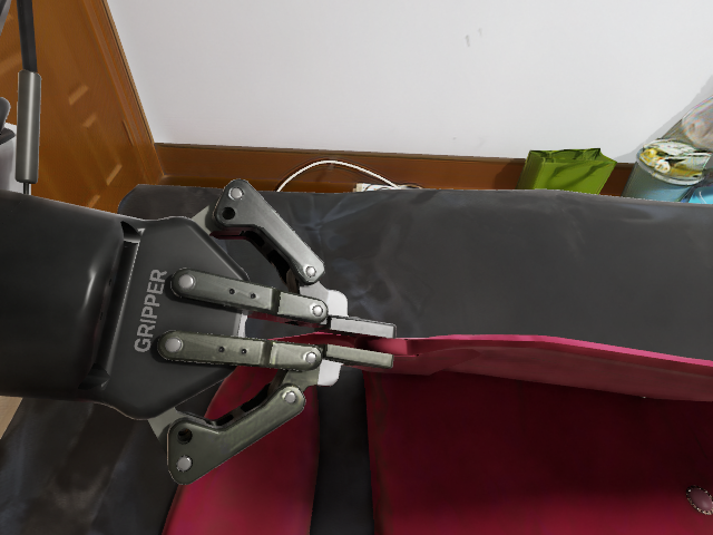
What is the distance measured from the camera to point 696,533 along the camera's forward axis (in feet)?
1.085

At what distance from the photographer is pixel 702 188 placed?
4.929 ft

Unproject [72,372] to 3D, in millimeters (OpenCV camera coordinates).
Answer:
(-95, 35, 144)

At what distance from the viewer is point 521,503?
1.125 feet

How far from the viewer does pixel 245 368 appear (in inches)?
16.48

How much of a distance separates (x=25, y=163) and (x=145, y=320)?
77mm

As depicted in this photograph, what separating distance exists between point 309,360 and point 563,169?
69.49 inches

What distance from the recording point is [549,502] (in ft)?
1.128

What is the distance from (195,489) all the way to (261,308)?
0.241 m

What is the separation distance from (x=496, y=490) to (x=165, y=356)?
0.301 metres

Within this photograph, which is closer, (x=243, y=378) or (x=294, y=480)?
(x=294, y=480)

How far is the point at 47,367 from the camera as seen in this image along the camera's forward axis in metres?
0.140

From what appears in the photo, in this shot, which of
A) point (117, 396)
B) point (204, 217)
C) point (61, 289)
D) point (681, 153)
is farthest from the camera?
point (681, 153)

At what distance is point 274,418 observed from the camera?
0.594ft

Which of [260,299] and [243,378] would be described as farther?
[243,378]

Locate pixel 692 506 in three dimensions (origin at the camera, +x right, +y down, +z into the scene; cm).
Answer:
(26.9, 19.1, 34.3)

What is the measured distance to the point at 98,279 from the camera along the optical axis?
0.474 feet

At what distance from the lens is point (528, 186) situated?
1749mm

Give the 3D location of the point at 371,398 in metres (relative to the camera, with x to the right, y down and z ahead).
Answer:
(0.014, 0.123, 0.402)

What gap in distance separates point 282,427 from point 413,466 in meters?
0.118

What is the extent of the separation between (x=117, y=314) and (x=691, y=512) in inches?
17.15

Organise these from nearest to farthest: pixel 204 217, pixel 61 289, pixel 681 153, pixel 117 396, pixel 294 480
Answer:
pixel 61 289
pixel 117 396
pixel 204 217
pixel 294 480
pixel 681 153

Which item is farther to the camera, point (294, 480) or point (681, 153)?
point (681, 153)
